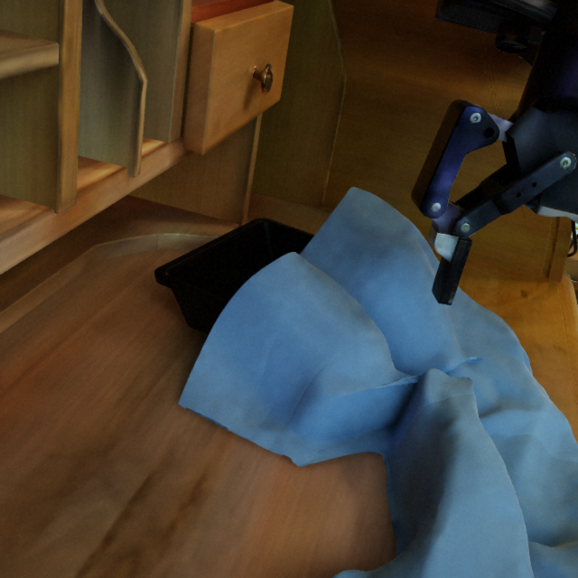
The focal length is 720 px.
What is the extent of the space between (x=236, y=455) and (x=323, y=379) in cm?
7.6

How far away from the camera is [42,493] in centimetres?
41.3

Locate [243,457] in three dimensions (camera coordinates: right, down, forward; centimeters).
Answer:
(-3.0, 10.9, 46.7)

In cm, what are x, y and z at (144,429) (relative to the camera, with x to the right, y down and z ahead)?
(-9.6, 9.3, 47.5)

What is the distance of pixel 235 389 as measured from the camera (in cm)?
51.0

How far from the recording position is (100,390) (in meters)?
0.504

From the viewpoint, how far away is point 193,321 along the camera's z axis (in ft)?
1.911

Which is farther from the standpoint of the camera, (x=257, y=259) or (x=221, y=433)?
(x=257, y=259)

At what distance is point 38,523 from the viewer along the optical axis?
1.291 ft

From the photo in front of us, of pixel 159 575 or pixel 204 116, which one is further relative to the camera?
pixel 204 116

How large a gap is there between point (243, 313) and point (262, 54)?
22.3cm

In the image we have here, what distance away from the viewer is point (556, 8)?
34.4 centimetres

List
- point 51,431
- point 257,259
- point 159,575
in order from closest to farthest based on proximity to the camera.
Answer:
point 159,575, point 51,431, point 257,259

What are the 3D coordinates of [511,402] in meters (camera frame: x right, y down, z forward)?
(0.159, 0.081, 0.514)

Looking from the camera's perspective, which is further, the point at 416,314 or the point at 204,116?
the point at 416,314

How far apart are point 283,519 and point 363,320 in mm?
156

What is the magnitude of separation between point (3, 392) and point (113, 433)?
8.4cm

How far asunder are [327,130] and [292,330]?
0.357m

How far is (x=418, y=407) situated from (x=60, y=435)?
0.751ft

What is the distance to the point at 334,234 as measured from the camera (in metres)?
0.594

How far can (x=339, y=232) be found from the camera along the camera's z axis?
59.4 centimetres

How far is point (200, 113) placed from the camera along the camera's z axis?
1.646 feet

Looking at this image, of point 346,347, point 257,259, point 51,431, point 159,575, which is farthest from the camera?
point 257,259
